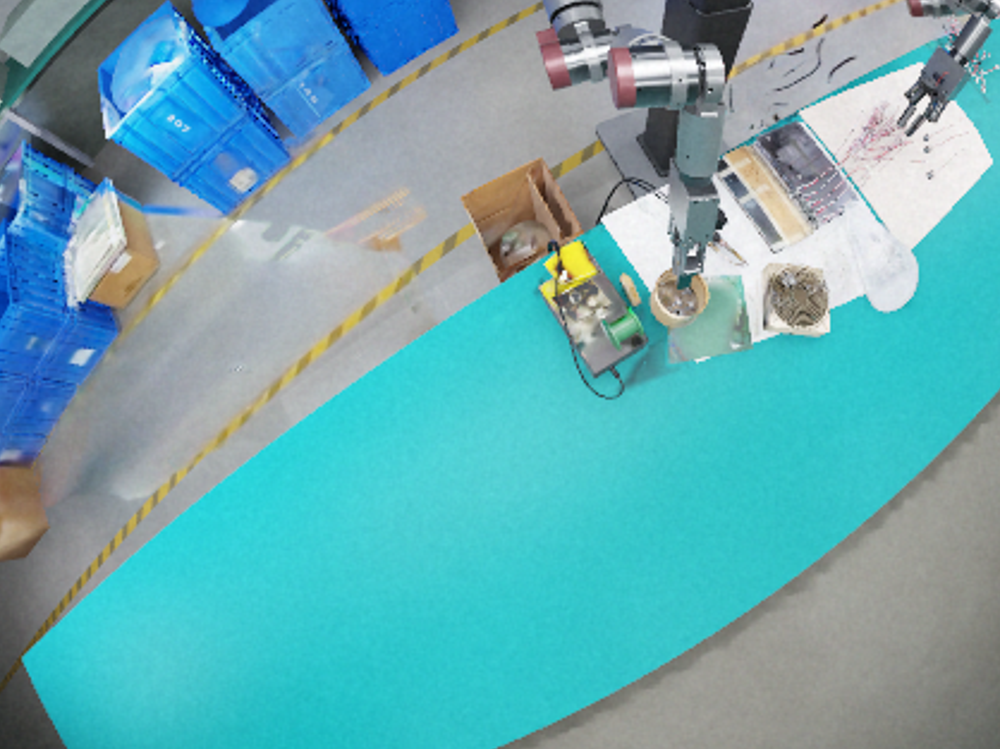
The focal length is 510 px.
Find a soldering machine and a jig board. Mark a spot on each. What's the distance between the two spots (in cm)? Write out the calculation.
Soldering machine: at (580, 276), depth ≈ 78.0 cm
Jig board: at (759, 166), depth ≈ 84.5 cm
Offset in the image plane ≈ 43.0 cm
Depth offset = 84.5 - 78.0 = 6.5 cm
Total distance = sqrt(offset in the image plane^2 + depth offset^2) = sqrt(43.0^2 + 6.5^2) = 43.5 cm
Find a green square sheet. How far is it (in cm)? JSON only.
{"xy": [711, 331], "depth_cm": 83.0}
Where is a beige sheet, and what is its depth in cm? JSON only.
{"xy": [831, 120], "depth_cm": 85.6}
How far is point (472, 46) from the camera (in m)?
1.788
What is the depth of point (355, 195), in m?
1.746
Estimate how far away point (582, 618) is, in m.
0.801
